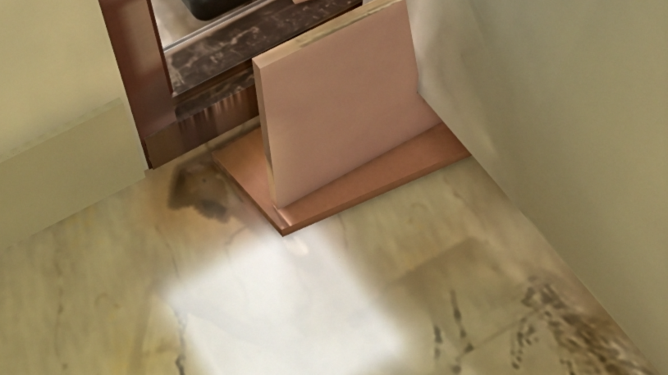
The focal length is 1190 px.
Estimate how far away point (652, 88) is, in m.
1.150
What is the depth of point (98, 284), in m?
1.601
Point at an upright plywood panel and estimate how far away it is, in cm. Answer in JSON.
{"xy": [294, 166], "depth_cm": 156.5}
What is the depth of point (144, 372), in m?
1.514
